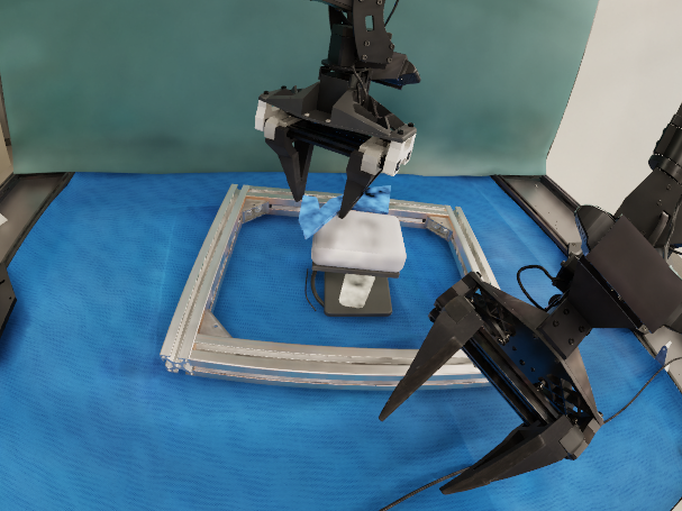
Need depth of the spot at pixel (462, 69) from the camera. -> Relative to the camera, the spot at pixel (462, 69) sits at a depth of 0.565 m.
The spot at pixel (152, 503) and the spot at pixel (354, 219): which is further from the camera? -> Of the spot at pixel (152, 503) and the spot at pixel (354, 219), the camera is farther from the spot at pixel (354, 219).
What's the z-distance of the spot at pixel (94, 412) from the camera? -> The spot at pixel (94, 412) appears at a camera distance of 0.248 m.
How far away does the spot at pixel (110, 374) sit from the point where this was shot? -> The distance from the camera to the spot at pixel (110, 374) is 0.282 m.
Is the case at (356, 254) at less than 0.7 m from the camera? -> Yes.
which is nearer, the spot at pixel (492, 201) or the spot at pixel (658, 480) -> Weighing the spot at pixel (492, 201) against the spot at pixel (658, 480) for camera distance, the nearer is the spot at pixel (658, 480).
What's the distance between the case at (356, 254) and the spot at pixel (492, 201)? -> Between the case at (356, 254) and the spot at pixel (492, 201), the distance is 0.424 m.
